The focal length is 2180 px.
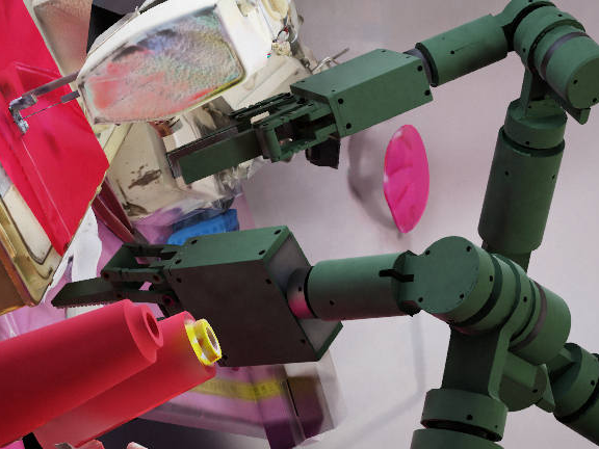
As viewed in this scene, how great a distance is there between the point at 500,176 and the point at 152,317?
2.714 feet

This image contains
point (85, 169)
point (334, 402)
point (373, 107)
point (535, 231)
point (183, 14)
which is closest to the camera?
point (183, 14)

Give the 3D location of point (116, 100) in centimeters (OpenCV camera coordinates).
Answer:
(-13.2, -9.0, 157.0)

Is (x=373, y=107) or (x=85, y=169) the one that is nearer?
(x=85, y=169)

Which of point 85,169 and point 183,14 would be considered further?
point 85,169

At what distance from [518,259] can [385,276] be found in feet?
2.077

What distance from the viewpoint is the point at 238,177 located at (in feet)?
6.977

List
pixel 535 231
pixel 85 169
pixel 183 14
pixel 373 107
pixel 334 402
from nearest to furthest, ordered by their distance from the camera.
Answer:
pixel 183 14 → pixel 85 169 → pixel 373 107 → pixel 535 231 → pixel 334 402

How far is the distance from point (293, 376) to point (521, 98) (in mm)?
461

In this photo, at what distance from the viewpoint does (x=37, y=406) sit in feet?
3.985

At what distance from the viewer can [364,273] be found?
146.8 cm

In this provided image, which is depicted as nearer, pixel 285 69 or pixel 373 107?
pixel 373 107

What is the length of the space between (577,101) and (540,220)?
16.1 centimetres

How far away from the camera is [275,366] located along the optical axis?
2.266 meters

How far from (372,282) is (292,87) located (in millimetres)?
512

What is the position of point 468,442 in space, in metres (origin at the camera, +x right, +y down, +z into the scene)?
(0.110, 0.142, 1.416)

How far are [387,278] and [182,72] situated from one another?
227 mm

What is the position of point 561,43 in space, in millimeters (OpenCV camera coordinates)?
(229, -159, 1907)

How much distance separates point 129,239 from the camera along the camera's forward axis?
6.714 ft

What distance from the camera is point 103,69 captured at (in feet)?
5.125

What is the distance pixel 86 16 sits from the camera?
70.19 inches

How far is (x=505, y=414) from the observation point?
144.7 cm

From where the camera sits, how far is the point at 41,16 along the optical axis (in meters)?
1.790
